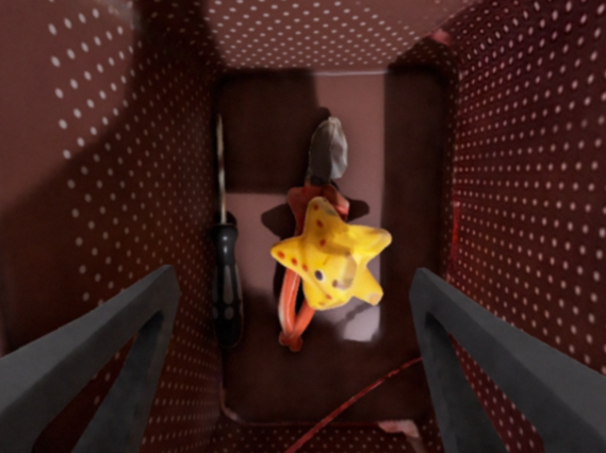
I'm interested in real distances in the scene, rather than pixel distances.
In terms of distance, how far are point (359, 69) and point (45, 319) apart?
0.673ft

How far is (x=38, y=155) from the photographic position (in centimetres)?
8.7

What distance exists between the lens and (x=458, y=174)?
0.629 ft

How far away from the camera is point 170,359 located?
0.160 metres

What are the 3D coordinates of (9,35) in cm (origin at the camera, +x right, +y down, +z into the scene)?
(-7.4, -4.8, 7.9)

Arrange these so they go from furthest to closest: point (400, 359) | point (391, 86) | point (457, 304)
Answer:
point (400, 359), point (391, 86), point (457, 304)

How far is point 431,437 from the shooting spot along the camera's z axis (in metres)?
0.219

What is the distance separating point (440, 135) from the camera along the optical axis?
0.210 meters

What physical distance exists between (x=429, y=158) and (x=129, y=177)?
0.593 feet

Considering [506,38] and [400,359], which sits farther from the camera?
[400,359]

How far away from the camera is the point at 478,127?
0.170m

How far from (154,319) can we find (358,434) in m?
0.195

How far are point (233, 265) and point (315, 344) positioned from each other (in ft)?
0.279

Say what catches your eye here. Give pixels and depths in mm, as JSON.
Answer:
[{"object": "black handled screwdriver", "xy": [224, 318], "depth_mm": 210}, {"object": "yellow starfish toy", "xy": [334, 256], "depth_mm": 172}, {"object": "red wire", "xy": [339, 409], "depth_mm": 188}]

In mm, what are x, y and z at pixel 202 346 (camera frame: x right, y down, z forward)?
(-63, 76, 201)

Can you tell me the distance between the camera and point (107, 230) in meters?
0.113

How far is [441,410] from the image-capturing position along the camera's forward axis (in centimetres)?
9.3
